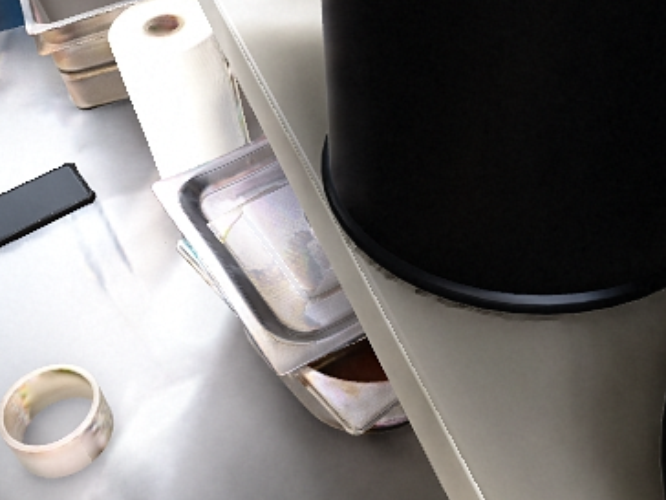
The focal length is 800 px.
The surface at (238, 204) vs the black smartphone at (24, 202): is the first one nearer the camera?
Yes
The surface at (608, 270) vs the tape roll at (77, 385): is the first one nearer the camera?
Yes
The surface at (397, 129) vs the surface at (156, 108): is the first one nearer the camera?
Yes
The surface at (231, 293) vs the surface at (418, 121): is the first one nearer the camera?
No
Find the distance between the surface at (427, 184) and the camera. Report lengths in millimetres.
160 millimeters
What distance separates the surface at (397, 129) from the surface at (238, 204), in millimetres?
626 millimeters
